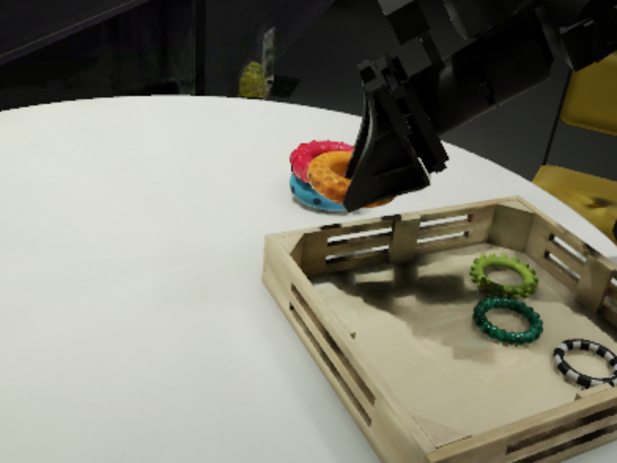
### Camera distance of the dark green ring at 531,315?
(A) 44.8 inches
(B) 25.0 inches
(B)

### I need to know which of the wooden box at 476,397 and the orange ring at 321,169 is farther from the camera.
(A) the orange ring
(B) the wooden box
(A)

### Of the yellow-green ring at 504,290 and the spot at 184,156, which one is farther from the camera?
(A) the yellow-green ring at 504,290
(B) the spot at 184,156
(B)

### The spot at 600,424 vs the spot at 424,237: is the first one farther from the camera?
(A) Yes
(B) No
(B)

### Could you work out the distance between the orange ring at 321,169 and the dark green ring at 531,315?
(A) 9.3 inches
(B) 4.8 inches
(A)

